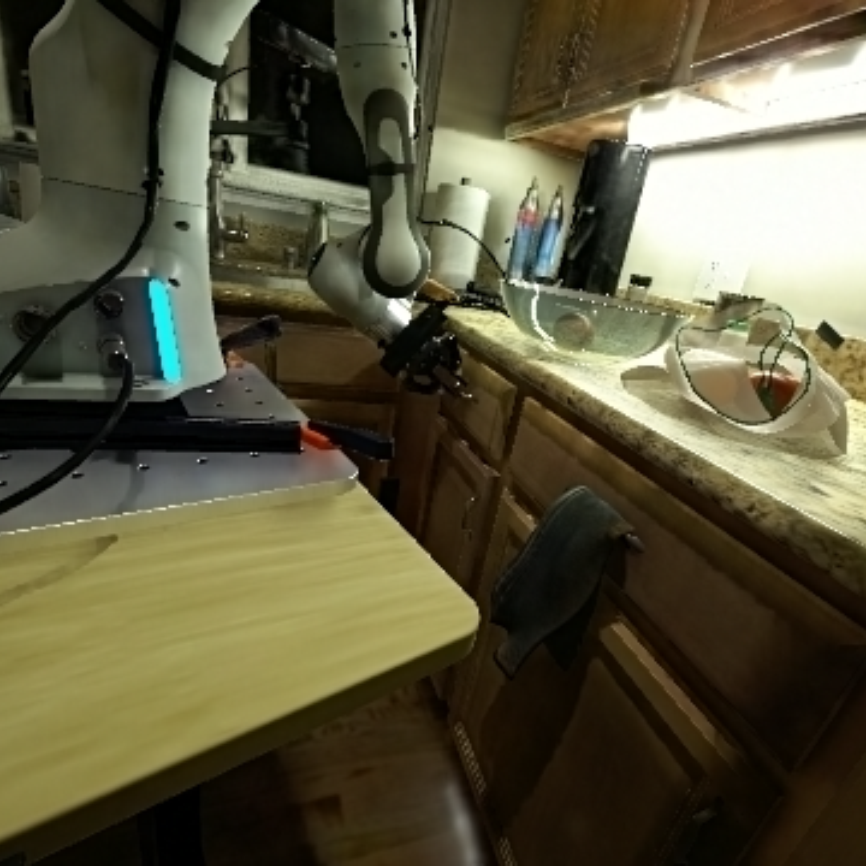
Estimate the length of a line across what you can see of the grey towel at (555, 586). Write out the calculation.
Real span ≈ 13.0 cm
Edge pixels: (508, 563), (595, 606)
Span in pixels = √((595 - 508)² + (606 - 563)²) = 97 px
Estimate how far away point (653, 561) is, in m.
0.499
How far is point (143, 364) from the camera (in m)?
0.368
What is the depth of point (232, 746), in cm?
19.2
